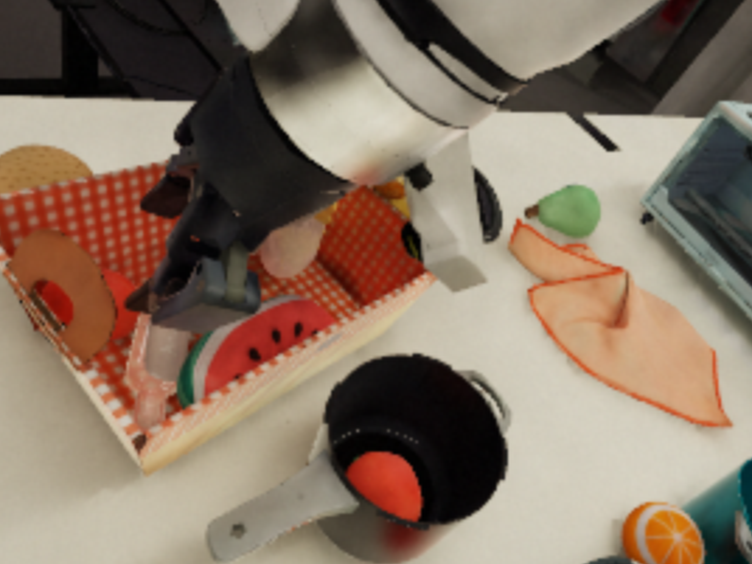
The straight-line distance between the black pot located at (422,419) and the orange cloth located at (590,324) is 10in.
